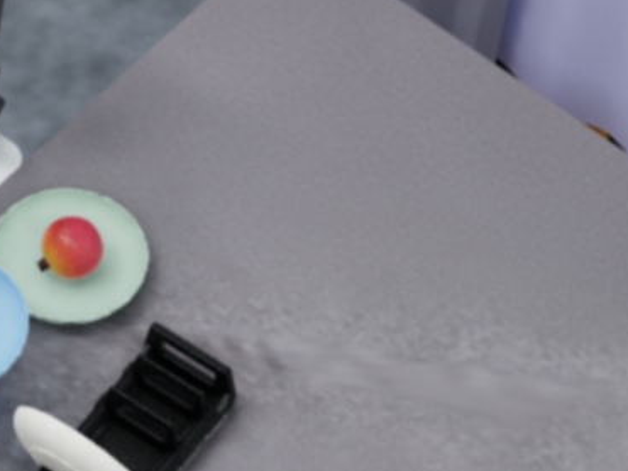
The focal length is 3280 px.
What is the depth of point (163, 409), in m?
3.988
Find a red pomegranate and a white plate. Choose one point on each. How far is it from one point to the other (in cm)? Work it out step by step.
Red pomegranate: pixel (66, 251), depth ~ 403.6 cm
White plate: pixel (70, 459), depth ~ 375.0 cm
Offset in the image plane ~ 24.2 cm
Depth offset = 403.6 - 375.0 = 28.6 cm
Total distance = sqrt(offset in the image plane**2 + depth offset**2) = sqrt(24.2**2 + 28.6**2) = 37.5 cm
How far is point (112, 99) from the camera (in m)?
4.263
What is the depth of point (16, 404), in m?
3.999
